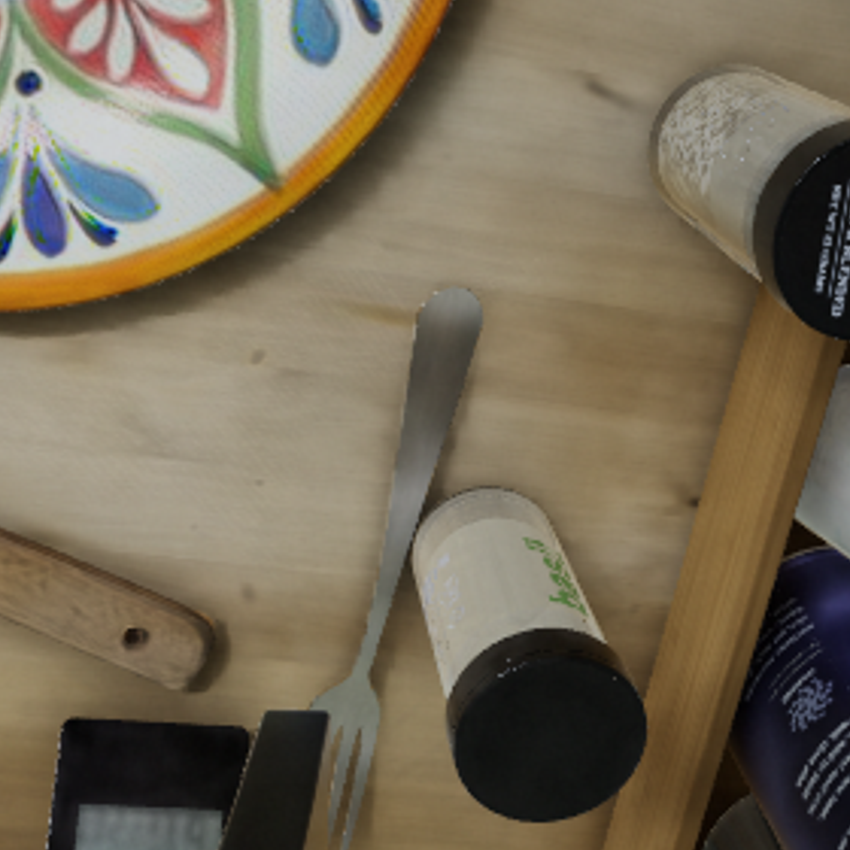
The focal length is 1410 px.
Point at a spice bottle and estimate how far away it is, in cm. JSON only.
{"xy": [508, 544], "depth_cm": 40.7}
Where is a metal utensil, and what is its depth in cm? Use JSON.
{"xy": [453, 305], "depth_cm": 41.9}
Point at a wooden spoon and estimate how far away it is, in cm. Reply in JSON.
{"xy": [65, 602], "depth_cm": 42.9}
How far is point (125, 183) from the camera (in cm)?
38.0
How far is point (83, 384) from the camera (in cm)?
41.5
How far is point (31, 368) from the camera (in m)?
0.41
